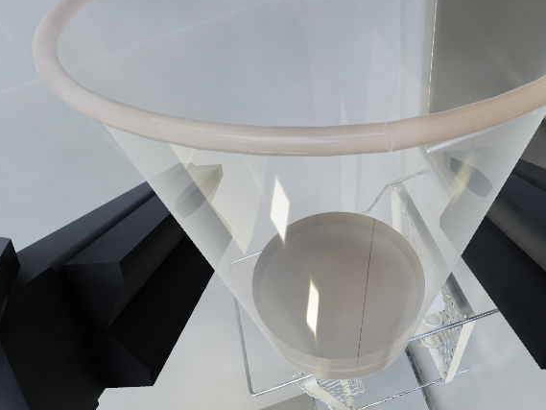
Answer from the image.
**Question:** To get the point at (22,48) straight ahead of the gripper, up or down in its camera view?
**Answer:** Up.

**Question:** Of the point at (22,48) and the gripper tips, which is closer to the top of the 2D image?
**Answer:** The point at (22,48).

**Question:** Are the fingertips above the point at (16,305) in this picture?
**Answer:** Yes.

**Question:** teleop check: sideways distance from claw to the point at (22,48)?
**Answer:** Left: 12.1 inches.

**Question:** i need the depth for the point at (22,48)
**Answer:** 15.0 inches.

